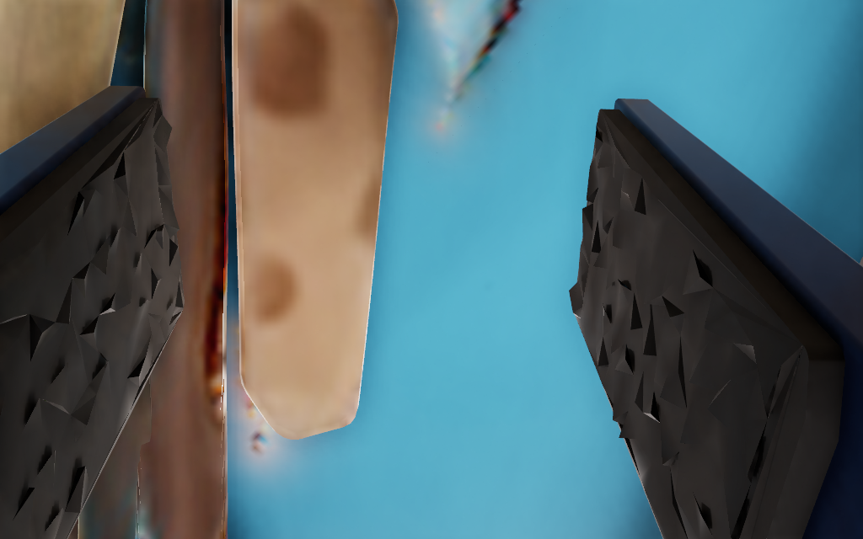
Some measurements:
How far does the small block at pixel (302, 182) sit to either side of the jaws? left by 1.0 cm
How far are the pincers' tips from the point at (640, 3)? roughly 6.1 cm
gripper axis vs the point at (507, 340): inside 2 cm? (yes/no) no
If the gripper were to line up with the point at (602, 422), would it shift left or right? right
